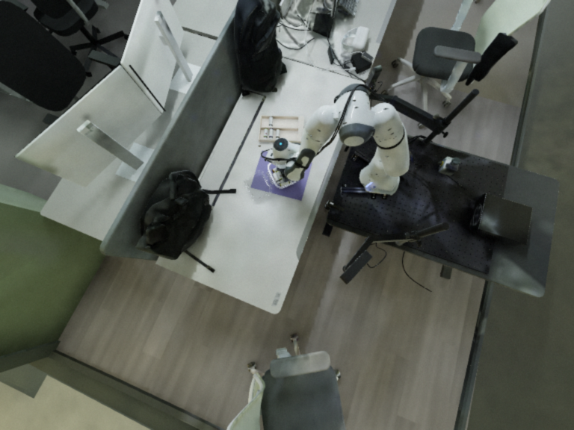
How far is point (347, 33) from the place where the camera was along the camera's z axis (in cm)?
172.3

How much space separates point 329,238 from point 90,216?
1.710m

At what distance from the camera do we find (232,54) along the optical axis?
4.684 feet

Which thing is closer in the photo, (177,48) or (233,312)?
(177,48)

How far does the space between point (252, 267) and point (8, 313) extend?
1617 millimetres

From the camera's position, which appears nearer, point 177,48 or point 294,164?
point 294,164

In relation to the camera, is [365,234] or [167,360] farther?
[167,360]

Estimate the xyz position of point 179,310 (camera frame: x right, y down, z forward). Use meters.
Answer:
(-0.894, 0.789, 2.024)

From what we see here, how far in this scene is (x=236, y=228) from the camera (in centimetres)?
144.0

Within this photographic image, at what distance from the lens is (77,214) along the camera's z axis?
1489mm

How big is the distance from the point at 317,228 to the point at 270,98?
1101mm

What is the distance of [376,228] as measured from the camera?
53.87 inches

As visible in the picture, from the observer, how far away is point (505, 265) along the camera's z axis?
1313mm

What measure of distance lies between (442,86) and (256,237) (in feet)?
6.671

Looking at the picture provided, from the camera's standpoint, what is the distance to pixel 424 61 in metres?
2.017

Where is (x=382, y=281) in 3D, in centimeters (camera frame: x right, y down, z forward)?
(79.3, 55.1, 203.5)

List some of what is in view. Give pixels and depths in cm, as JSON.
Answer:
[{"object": "black bag", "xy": [182, 213], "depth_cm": 116.6}, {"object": "black box", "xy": [492, 212], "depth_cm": 128.7}, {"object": "wooden tray", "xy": [292, 123], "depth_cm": 159.8}, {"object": "chair", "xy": [285, 407], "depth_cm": 145.5}, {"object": "black backpack", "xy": [265, 61], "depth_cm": 149.7}]

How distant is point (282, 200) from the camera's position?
1.475 metres
